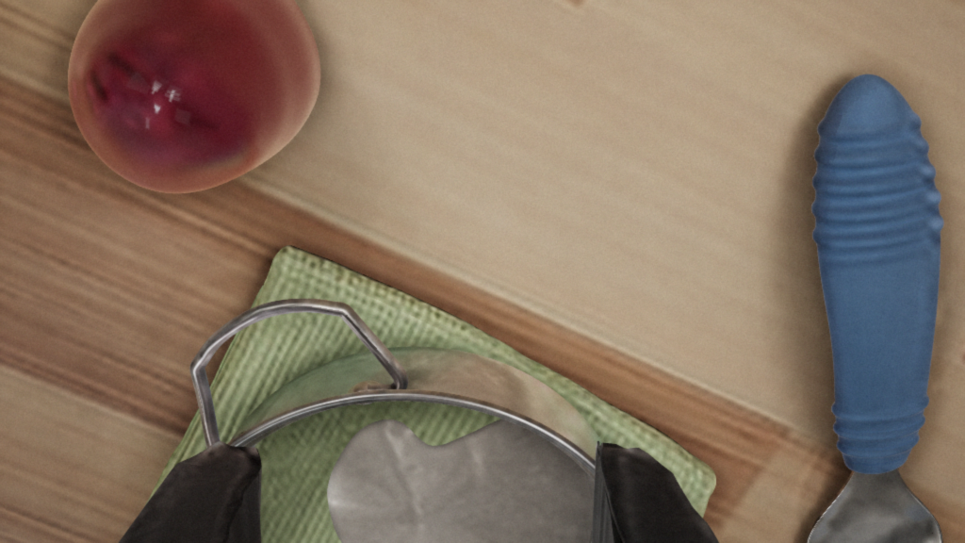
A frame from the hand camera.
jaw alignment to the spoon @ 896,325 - 3.4 in right, then 0.2 in up
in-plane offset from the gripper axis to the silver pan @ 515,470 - 0.6 in right, then 1.4 in down
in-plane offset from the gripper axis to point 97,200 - 2.7 in left, then 0.9 in up
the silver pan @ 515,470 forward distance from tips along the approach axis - 2.4 in
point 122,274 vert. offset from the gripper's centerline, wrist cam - 0.3 in up
